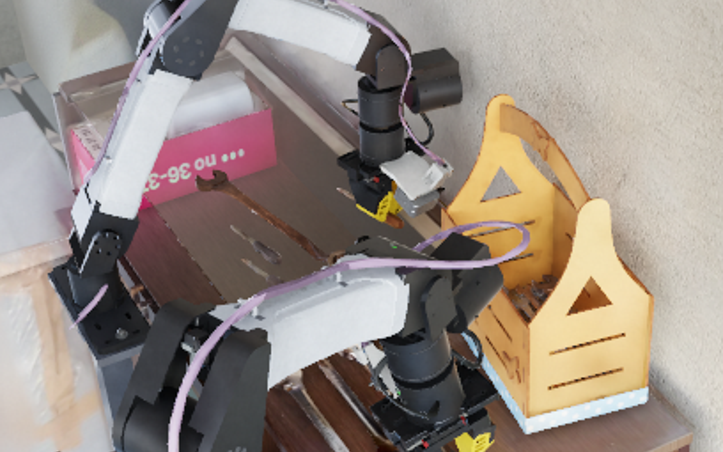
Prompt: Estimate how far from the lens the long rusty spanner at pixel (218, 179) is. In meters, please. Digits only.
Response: 1.88

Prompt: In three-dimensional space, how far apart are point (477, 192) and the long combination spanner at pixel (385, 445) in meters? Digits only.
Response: 0.32

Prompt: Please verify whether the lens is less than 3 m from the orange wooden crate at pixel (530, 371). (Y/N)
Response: Y.

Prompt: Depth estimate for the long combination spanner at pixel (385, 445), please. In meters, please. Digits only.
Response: 1.42

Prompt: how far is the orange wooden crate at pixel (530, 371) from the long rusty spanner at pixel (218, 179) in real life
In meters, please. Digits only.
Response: 0.65

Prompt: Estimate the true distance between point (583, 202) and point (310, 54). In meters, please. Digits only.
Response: 0.96

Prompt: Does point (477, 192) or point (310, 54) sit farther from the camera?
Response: point (310, 54)

